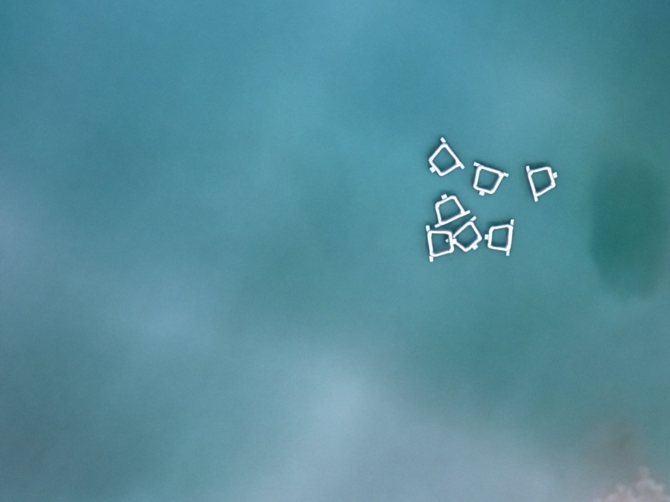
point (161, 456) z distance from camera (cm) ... 24.5
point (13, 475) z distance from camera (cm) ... 23.9
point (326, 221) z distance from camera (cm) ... 23.0
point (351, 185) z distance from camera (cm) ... 22.7
